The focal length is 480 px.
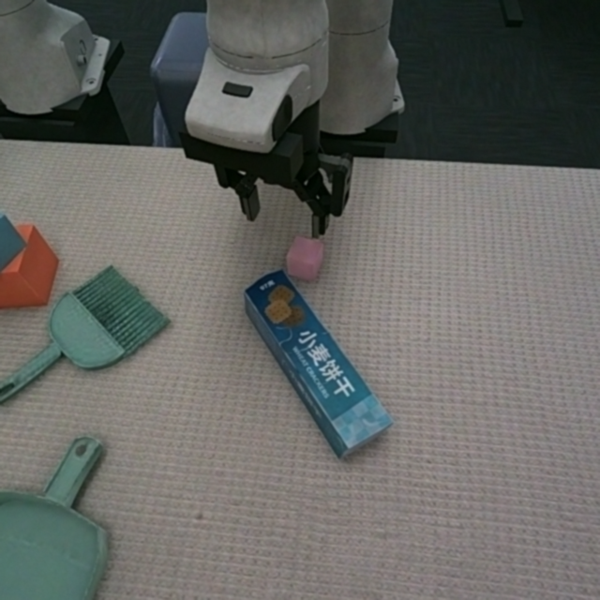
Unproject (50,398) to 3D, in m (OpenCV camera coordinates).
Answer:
(-0.269, 0.107, 0.512)

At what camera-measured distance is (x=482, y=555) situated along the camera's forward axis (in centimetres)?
42.4

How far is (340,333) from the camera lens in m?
0.548

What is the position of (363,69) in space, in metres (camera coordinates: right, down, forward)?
(0.086, -0.312, 0.646)

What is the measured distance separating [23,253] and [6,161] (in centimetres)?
27.9

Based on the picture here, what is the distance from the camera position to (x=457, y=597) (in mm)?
407

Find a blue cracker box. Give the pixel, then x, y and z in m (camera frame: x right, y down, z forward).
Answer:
(339, 406), at (0.038, 0.102, 0.457)

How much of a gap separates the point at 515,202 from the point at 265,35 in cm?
46.8

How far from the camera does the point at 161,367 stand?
1.739 feet

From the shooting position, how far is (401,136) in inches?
71.79

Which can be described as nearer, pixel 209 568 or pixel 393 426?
pixel 209 568

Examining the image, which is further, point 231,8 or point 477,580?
point 477,580

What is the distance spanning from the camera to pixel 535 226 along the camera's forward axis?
62.8 centimetres

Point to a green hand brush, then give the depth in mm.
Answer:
(82, 331), 547 mm

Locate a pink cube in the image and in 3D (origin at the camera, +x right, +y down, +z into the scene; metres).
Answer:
(308, 262), at (0.011, -0.044, 0.562)

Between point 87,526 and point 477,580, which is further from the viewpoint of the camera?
point 87,526

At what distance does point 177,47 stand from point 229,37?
2.055ft

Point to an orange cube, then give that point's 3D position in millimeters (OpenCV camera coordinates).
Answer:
(37, 273), at (-309, -31, 560)

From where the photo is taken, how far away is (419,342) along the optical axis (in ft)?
1.770

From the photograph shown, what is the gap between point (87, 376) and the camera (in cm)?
52.6

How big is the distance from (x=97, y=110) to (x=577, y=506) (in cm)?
89.6
